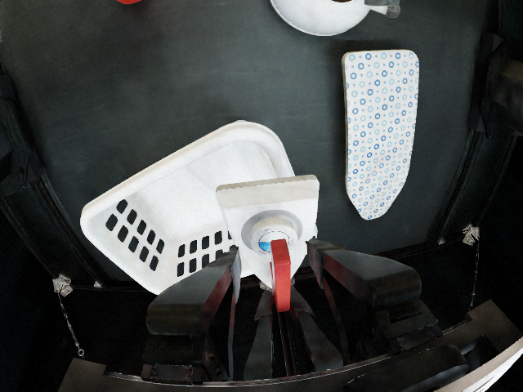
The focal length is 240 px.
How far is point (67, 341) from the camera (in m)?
0.377
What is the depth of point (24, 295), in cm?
35.4
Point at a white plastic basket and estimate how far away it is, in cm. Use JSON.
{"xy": [198, 170], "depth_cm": 34.4}
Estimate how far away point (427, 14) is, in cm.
22.2
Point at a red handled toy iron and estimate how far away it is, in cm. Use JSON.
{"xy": [265, 216], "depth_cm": 17.3}
